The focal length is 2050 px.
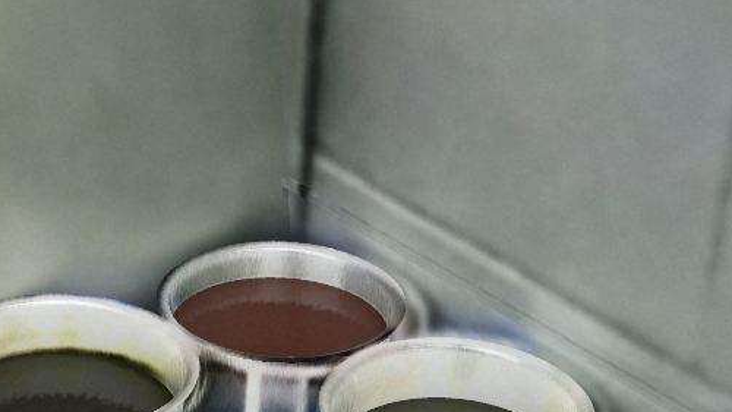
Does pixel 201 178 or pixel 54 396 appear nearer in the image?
pixel 54 396

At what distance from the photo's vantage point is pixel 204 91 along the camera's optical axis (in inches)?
53.95

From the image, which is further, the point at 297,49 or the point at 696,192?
the point at 297,49

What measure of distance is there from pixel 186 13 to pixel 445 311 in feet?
0.850

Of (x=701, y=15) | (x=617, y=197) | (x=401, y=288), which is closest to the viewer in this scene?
(x=701, y=15)

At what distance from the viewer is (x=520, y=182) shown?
4.124ft

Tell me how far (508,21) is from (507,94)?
1.80 inches

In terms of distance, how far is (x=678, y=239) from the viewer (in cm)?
117.0

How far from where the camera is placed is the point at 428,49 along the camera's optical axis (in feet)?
4.242

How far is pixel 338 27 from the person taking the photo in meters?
1.354

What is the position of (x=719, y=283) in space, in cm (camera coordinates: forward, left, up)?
(115.4, -19.9, -4.4)

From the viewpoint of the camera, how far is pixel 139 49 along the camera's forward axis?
1.329 m

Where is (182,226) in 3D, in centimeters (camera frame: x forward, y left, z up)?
(138.0, 12.4, -1.4)

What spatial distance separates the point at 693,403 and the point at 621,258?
9.4cm

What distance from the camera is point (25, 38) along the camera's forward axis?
127.1 centimetres

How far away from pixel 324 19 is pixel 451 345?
26.0 centimetres

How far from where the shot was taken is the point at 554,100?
4.001 ft

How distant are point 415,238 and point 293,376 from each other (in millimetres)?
162

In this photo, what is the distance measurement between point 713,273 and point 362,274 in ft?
0.862

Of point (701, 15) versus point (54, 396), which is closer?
point (701, 15)

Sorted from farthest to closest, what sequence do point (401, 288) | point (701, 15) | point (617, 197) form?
point (401, 288), point (617, 197), point (701, 15)

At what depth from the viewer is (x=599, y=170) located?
1204 millimetres

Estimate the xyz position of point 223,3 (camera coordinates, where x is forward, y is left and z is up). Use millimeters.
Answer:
(1366, 95, 135)
